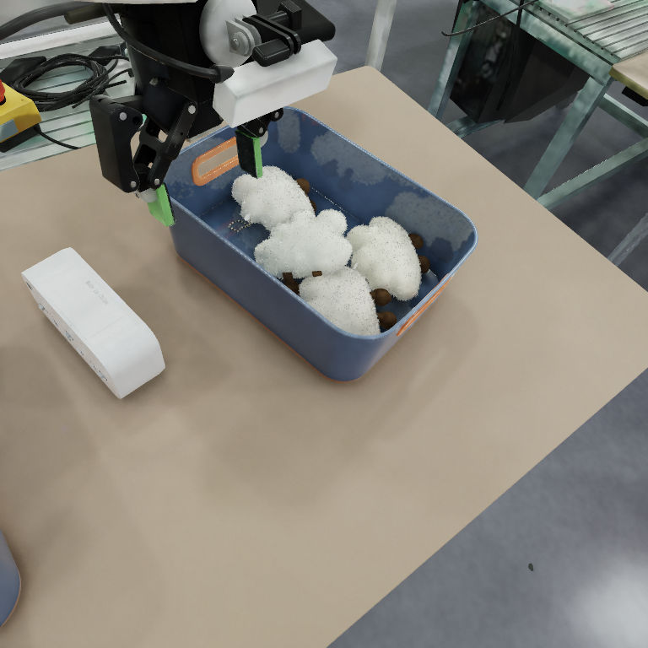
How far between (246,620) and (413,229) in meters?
0.401

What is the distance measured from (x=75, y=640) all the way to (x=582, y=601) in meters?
1.281

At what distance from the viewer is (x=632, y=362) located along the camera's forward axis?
557 mm

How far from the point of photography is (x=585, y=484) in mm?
1423

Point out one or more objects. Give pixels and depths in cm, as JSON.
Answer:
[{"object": "white plush toy", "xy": [292, 239], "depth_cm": 51.2}, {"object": "white rounded box", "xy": [102, 329], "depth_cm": 41.6}]

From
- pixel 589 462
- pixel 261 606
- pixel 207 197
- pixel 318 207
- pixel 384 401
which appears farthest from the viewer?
pixel 589 462

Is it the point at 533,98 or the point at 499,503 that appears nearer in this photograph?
the point at 499,503

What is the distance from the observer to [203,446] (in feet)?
1.458

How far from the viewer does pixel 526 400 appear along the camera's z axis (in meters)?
0.512

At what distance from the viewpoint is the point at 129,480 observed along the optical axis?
42.1cm

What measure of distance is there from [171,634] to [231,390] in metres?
0.195

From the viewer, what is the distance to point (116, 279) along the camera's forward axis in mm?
530

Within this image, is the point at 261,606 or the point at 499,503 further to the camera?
the point at 499,503

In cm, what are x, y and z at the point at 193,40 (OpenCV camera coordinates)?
(-7.5, -16.4, 29.8)

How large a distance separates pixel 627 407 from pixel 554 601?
0.653m

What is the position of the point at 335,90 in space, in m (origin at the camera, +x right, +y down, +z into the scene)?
(0.017, -0.350, 0.774)

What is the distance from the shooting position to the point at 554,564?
1.290 m

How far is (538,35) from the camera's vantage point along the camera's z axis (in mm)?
1451
